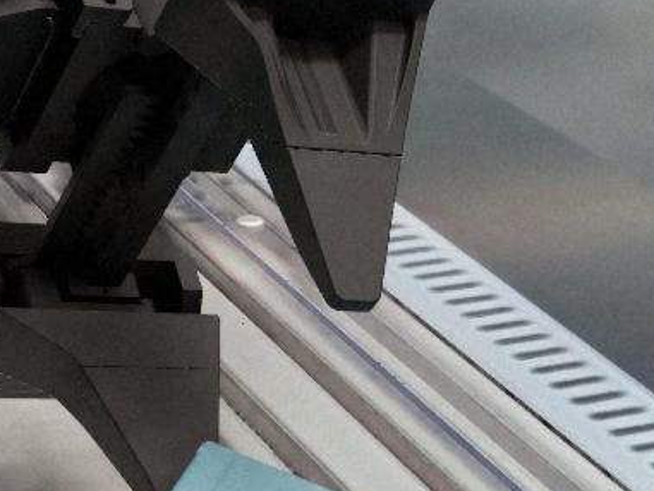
- which nearer the spot at (182, 359) or the spot at (527, 100): spot at (182, 359)
- the spot at (69, 375) range from camera (millimeters): 563
- 3D dist the spot at (527, 100) to the spot at (635, 294) (millimeters): 200
- depth reading for the spot at (635, 294) (millimeters): 749
- lens-to-spot at (332, 320) distance (millimeters): 717
